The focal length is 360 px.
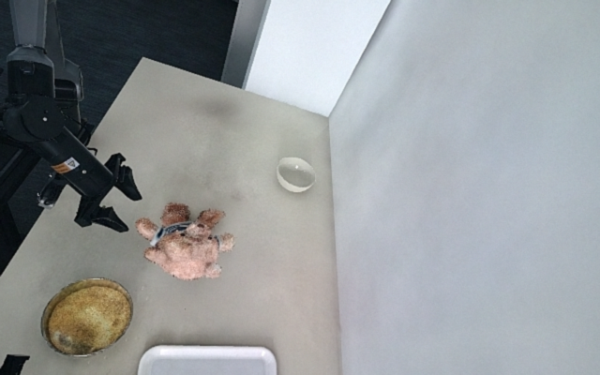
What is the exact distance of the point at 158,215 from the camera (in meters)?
0.864

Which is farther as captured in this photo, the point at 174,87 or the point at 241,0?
the point at 241,0

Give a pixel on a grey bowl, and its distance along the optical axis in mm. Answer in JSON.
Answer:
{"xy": [103, 282], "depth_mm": 671}

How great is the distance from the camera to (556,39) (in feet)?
1.566

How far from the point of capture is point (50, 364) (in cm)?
61.0

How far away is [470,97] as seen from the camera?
628 mm

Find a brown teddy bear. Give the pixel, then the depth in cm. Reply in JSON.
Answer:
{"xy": [183, 257], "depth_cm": 63.4}

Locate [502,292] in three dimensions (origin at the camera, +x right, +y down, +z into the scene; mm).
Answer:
(267, 137, 468)

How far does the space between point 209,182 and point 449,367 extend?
0.714 m

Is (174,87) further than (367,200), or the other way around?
(174,87)

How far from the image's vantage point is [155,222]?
2.782ft

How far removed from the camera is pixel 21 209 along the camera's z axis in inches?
59.04

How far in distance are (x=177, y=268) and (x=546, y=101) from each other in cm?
63.0

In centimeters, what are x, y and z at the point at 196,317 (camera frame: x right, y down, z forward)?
(-21.7, 27.1, 74.4)

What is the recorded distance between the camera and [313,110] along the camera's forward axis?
1.388 metres

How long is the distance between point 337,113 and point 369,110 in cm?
27.6

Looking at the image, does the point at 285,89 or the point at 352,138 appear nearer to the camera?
the point at 352,138

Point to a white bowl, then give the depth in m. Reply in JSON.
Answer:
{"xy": [294, 175], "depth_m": 1.105}

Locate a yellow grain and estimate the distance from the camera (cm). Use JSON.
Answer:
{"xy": [82, 311], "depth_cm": 63.7}

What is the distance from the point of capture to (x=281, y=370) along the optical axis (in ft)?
2.417

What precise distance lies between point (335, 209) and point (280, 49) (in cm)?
57.8
